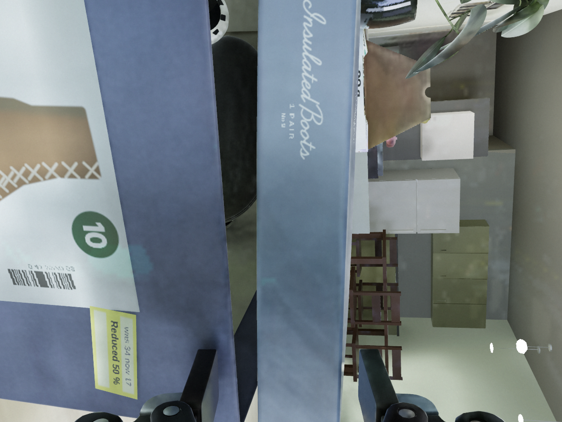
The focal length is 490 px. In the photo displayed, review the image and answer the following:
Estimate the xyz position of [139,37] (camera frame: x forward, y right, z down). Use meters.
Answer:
(0.150, -0.043, -0.053)

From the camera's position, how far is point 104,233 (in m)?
0.179

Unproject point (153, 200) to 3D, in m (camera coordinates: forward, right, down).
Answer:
(0.170, -0.044, -0.004)

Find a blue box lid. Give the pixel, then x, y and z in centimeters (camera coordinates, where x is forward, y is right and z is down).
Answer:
(305, 85), at (16.2, 0.8, -4.2)

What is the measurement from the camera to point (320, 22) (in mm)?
159

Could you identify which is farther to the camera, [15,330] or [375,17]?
[375,17]

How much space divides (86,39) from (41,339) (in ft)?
0.416

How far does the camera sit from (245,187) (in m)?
0.350

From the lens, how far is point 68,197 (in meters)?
0.176

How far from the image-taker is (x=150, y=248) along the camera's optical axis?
0.178 metres

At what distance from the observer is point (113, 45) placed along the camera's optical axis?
0.153m

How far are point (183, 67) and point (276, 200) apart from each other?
53 millimetres

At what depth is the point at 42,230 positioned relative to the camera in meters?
0.184

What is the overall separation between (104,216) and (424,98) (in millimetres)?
996

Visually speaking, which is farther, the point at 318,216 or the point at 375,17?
the point at 375,17

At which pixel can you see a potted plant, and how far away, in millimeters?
(529, 17), 882 millimeters

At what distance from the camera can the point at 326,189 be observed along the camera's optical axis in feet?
0.553

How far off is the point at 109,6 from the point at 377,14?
751mm

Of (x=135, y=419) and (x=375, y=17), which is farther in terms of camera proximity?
(x=135, y=419)
